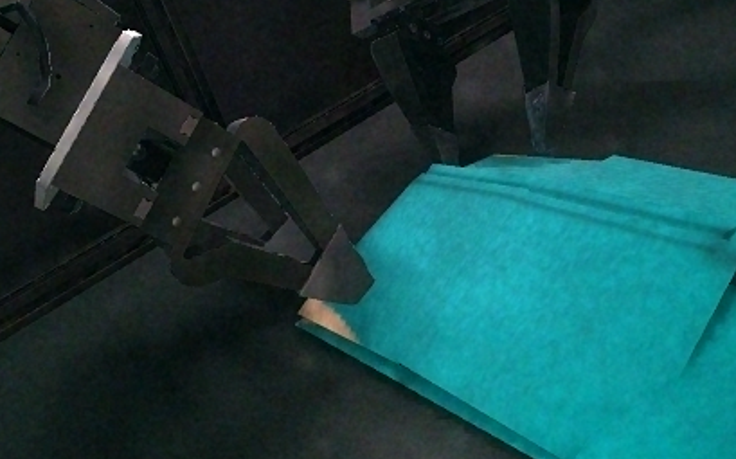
Quick one: depth of the spot at pixel x=407, y=110? Reply in plain English.
Maybe 32.1 cm.

what depth is the spot at pixel x=699, y=285 at
Reply in plain English.
Its depth is about 17.3 cm.

i need the depth for the spot at pixel x=445, y=353
Reply in plain English.
It's roughly 20.1 cm from the lens.

checking depth order, the spot at pixel x=276, y=141 or the spot at pixel x=188, y=335 nearer the camera? Reply in plain English.
The spot at pixel x=276, y=141 is nearer the lens.

Please determine how far apart the spot at pixel x=276, y=141 and the spot at pixel x=445, y=353 are. Reply in plain English.
~9.1 cm

The spot at pixel x=191, y=110 closer than 20 cm to the lens? Yes or no?
Yes.

I want to know how far the spot at pixel x=188, y=335 is from the spot at pixel x=191, y=110. Reply in plain English.
Just about 16.6 cm.

